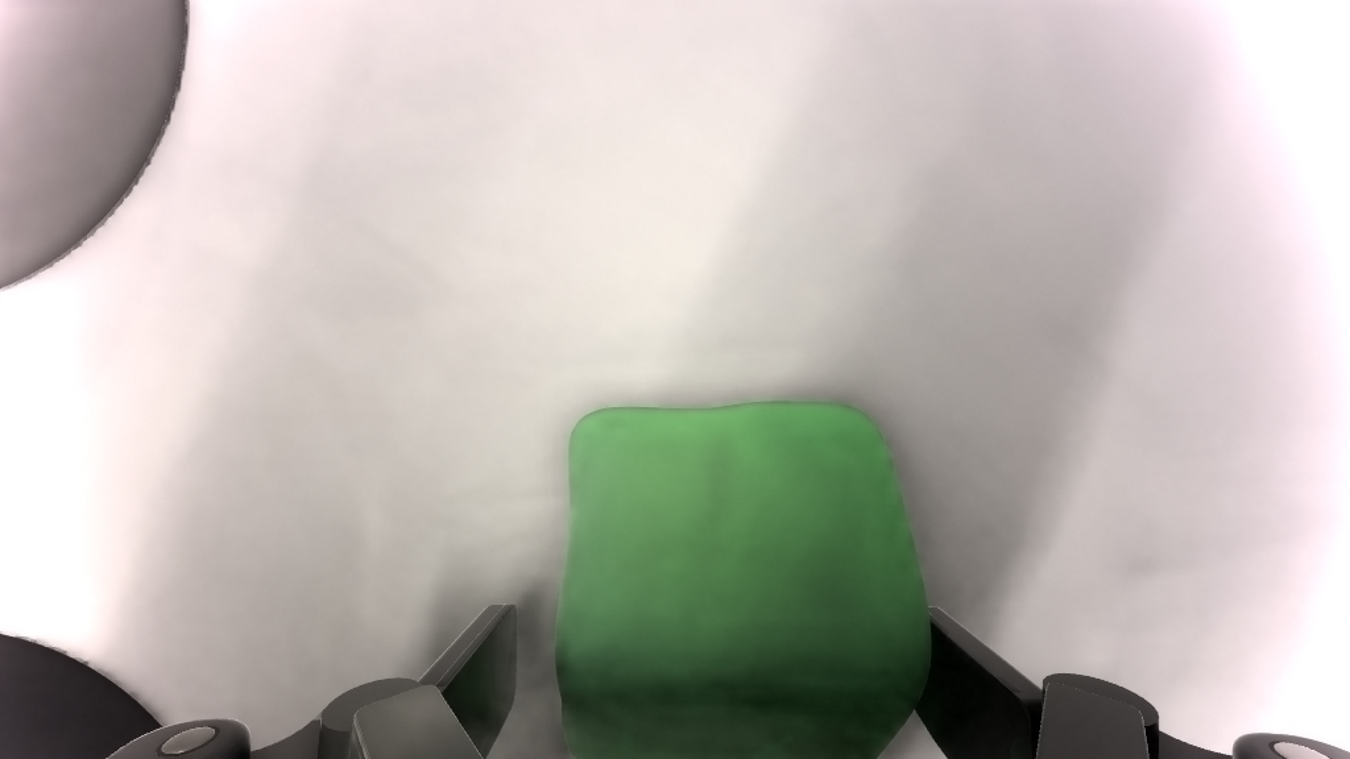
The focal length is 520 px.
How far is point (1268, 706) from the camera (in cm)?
14.4
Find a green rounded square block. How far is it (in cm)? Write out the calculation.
Position in the image: (758, 587)
Edges: (561, 579), (922, 579)
Size in pixels = 922 − 561 = 361 px
Real size ≈ 7.3 cm
Distance from the camera = focal length × real size ÷ size in pixels = 520 × 7.3 ÷ 361 = 10.5 cm
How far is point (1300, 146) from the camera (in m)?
0.14
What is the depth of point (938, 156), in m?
0.15
